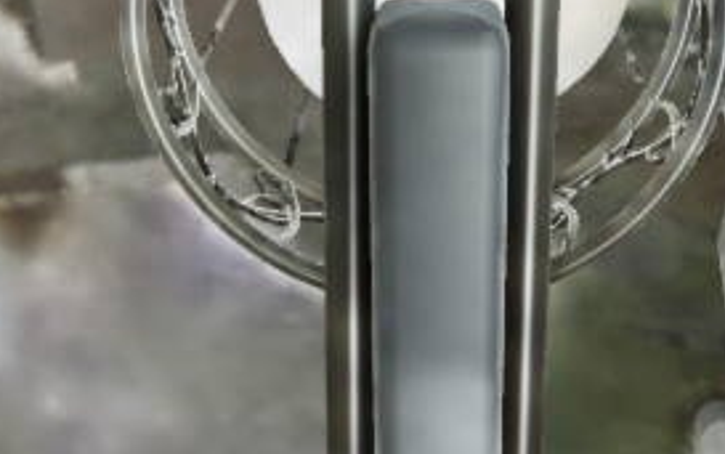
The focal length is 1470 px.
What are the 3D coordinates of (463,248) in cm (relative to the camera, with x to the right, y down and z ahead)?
(1.0, 0.2, 15.0)

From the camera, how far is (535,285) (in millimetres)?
159

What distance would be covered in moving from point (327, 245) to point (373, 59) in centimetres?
2.5

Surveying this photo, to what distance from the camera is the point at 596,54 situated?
495 mm

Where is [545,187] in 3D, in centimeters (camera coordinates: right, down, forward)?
(1.9, -0.4, 15.5)

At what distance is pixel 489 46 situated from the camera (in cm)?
14.2

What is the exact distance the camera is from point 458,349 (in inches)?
6.09

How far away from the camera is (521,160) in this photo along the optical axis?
15.4 cm

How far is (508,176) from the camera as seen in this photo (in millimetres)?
155

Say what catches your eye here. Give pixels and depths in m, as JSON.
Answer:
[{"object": "toilet paper stand", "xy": [407, 211], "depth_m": 0.149}]

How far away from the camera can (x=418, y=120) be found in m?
0.145

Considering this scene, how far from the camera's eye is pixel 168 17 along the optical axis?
42.8 centimetres
